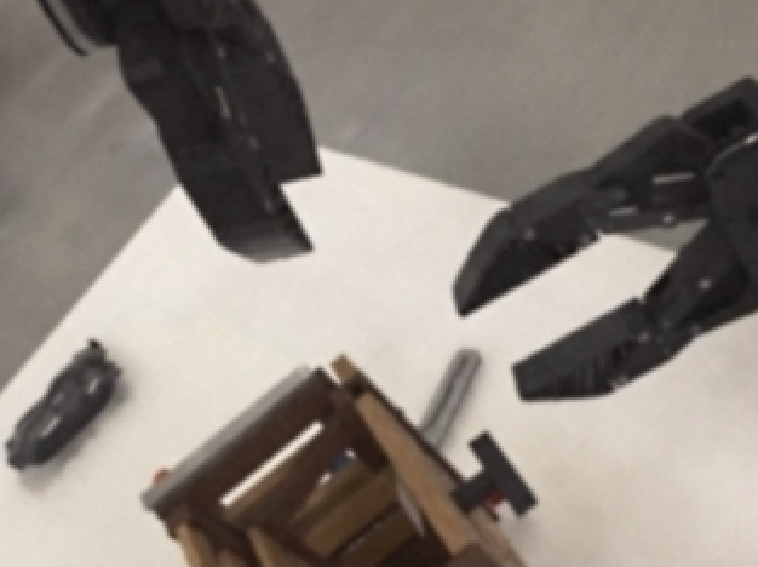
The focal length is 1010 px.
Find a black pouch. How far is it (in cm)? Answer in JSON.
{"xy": [61, 417], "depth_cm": 85.7}
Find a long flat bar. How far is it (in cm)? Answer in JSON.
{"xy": [471, 359], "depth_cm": 72.9}
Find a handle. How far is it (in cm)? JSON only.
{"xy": [483, 483], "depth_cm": 46.8}
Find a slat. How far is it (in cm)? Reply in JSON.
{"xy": [415, 478], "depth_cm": 43.5}
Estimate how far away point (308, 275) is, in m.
0.867
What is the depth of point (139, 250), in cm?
99.7
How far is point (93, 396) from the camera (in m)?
0.867
